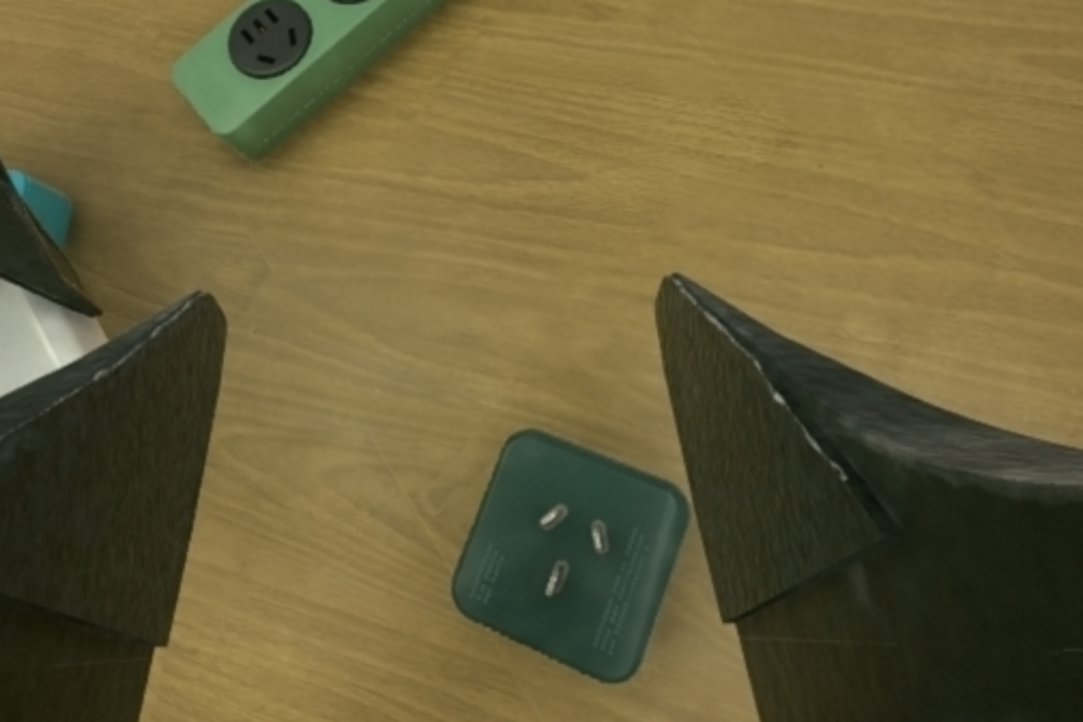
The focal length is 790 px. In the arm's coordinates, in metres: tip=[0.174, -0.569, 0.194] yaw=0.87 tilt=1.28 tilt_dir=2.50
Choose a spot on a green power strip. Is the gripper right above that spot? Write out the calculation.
Green power strip: pixel (304, 44)
Spot straight below the gripper: (536, 380)
Gap right in the picture ~ -0.080 m
Gap up in the picture ~ 0.134 m
Picture right, in the arm's axes = (cos(yaw), sin(yaw)) = (cos(0.87), sin(0.87)) = (0.645, 0.764)
Picture up, in the arm's axes = (-sin(yaw), cos(yaw)) = (-0.764, 0.645)
Move = gap right * picture right + gap up * picture up = -0.080 * (0.645, 0.764) + 0.134 * (-0.764, 0.645) = (-0.154, 0.025) m
Target = tip + move = (0.174, -0.569) + (-0.154, 0.025) = (0.020, -0.544) m
Distance to move = sqrt((-0.154)**2 + 0.025**2) = 0.156 m
Lined up (within 0.02 m)? 0.156 >= 0.02, so no
